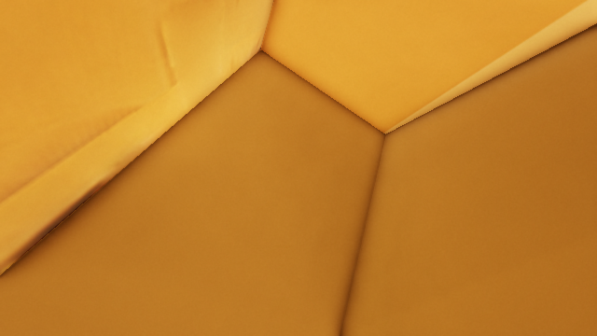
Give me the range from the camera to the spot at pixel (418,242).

Maybe 13.4 centimeters.

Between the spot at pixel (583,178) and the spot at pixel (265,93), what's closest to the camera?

The spot at pixel (583,178), by the look of it.

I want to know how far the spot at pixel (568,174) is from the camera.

Its depth is about 9.0 centimeters.

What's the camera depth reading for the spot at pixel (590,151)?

Looks like 8.8 centimeters.

